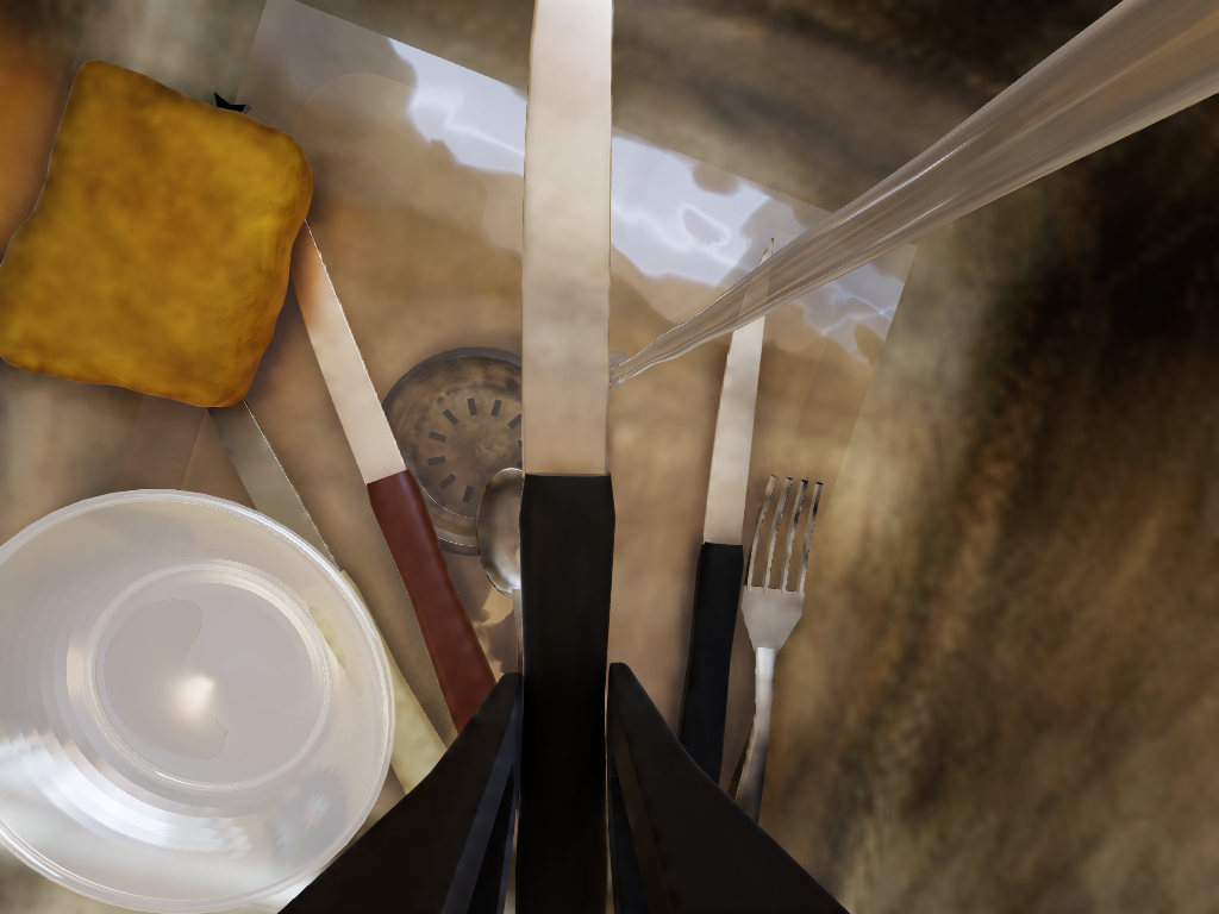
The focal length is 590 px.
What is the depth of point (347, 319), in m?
0.19
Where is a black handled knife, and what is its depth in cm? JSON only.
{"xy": [566, 119], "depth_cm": 8.7}
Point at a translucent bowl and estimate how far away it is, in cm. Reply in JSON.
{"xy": [255, 739], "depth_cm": 19.3}
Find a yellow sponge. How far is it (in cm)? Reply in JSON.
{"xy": [138, 202], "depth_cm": 15.4}
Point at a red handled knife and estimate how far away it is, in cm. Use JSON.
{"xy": [386, 475], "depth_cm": 19.1}
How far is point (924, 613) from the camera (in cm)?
19.6
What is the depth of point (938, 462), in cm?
20.2
